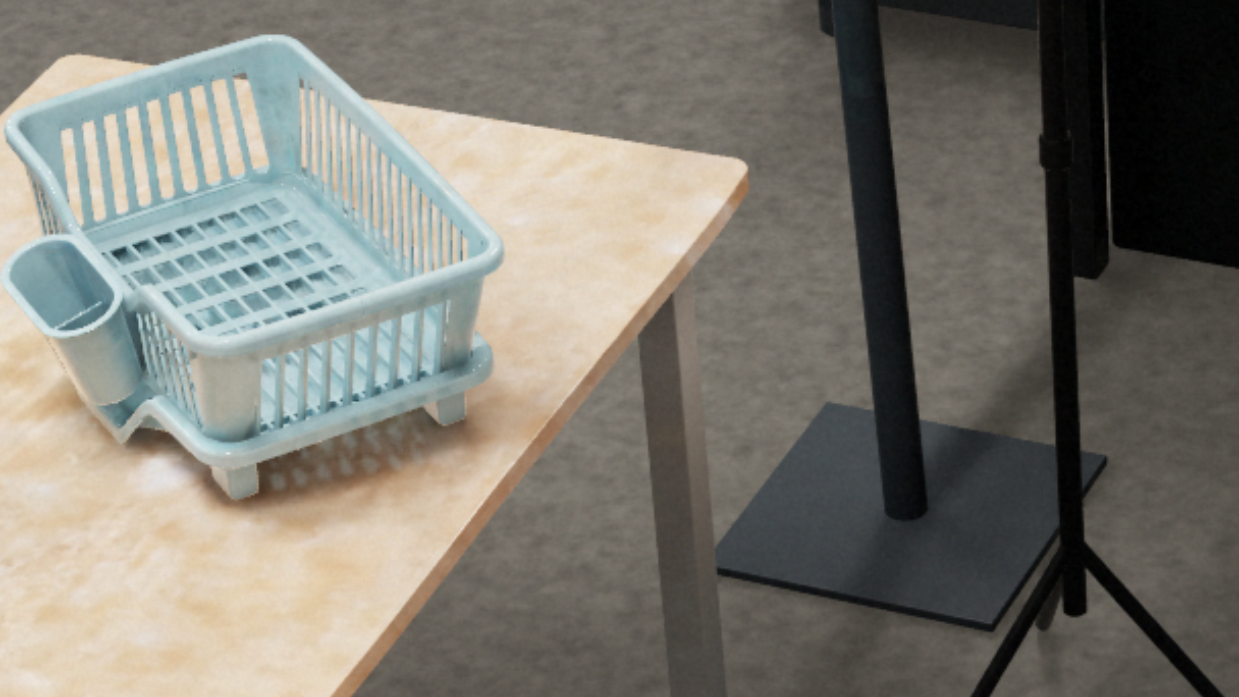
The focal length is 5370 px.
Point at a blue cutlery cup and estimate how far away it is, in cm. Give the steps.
Position in the image: (68, 282)
Edge pixels: (30, 241), (134, 389)
Size in pixels = sqrt((134 - 30)**2 + (389 - 241)**2) = 181 px
True size ~ 15.6 cm
Depth = focal length * true size / size in pixels = 5370 * 15.6 / 181 = 462.8 cm
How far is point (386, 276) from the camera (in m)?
4.536
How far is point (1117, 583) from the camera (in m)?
5.010
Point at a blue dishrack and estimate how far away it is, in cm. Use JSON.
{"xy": [318, 312], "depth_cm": 423.4}
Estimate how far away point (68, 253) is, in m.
4.443
